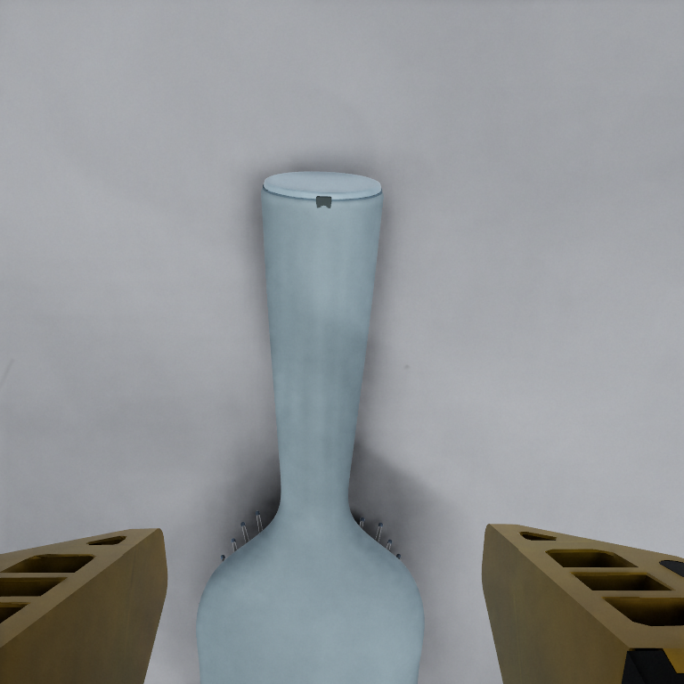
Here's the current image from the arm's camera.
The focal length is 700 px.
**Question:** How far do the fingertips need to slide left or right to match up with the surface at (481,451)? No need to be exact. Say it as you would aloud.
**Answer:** right: five centimetres

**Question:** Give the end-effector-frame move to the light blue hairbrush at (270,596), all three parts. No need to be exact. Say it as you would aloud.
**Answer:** left: two centimetres, down: five centimetres, forward: five centimetres

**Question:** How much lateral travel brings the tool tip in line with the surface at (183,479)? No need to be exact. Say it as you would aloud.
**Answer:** left: five centimetres

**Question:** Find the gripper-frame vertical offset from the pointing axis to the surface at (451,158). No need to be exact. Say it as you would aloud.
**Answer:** up: seven centimetres

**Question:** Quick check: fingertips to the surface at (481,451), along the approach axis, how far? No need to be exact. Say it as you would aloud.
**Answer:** nine centimetres

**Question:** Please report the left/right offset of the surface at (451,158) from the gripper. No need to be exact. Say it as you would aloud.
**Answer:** right: three centimetres

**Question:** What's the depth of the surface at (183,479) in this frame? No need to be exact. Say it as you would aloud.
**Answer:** twenty-three centimetres

